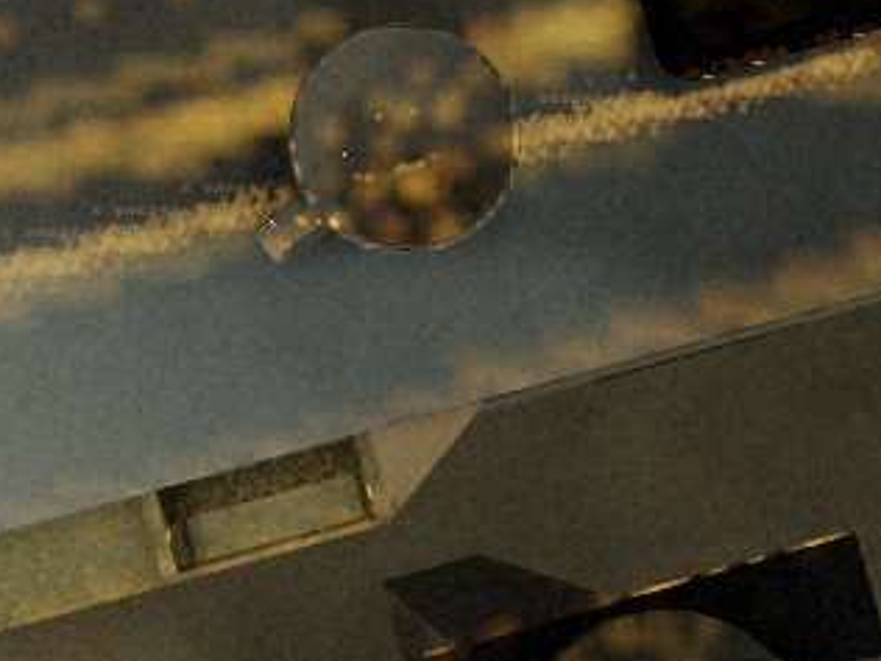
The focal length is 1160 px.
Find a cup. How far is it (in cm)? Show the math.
Location: (439, 154)
Endpoints: (287, 144), (520, 131)
Size in pixels = sqrt((520 - 287)^2 + (144 - 131)^2) = 233 px
Physical size ≈ 10.7 cm
Depth = focal length * physical size / size in pixels = 1160 * 10.7 / 233 = 53.3 cm
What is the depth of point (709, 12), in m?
0.601
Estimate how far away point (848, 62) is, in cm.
60.7
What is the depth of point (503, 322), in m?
0.591
